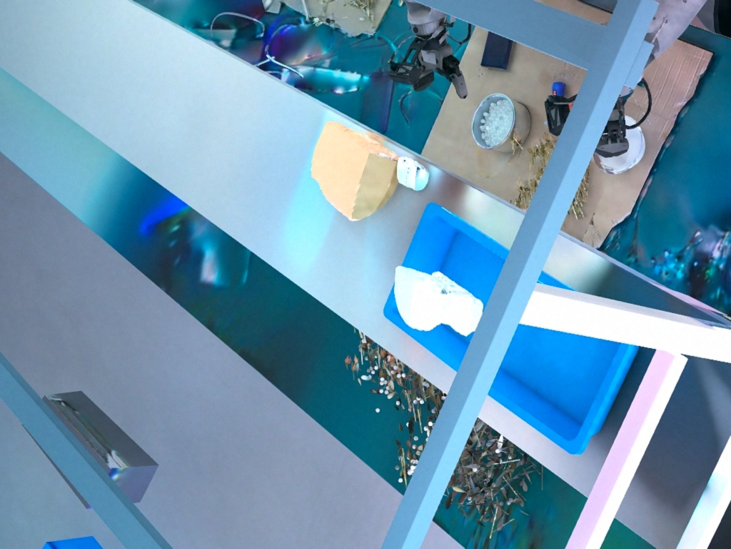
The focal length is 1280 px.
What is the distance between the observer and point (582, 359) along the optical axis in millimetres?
2047

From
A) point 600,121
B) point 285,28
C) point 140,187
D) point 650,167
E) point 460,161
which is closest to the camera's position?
point 600,121

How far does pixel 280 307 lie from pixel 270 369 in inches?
6.39

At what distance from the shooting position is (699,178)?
248.8cm

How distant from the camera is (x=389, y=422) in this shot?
3000mm

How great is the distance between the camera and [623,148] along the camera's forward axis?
237.8 centimetres

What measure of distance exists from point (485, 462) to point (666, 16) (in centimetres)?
107.0

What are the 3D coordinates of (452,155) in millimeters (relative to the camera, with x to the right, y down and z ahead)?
(202, -275, 2966)

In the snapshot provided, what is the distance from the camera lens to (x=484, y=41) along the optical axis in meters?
2.947

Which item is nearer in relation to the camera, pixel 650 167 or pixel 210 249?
pixel 650 167

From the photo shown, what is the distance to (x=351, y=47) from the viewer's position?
10.814 feet

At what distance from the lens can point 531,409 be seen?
2043mm

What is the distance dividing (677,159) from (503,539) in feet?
2.846

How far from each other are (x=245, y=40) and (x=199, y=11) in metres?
0.276

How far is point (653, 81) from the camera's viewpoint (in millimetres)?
2589

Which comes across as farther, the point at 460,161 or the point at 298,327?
the point at 298,327

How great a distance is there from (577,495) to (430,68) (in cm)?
92.7

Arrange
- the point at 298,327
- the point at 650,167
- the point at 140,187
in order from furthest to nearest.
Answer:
the point at 140,187, the point at 298,327, the point at 650,167

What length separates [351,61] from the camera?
3.288 m

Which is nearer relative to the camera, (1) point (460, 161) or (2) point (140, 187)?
(1) point (460, 161)

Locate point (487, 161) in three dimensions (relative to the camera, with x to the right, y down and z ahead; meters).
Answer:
(0.275, -0.253, 2.884)

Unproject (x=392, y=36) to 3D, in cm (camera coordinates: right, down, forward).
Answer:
(6.8, -59.2, 318.8)

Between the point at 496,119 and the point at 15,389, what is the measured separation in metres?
1.226
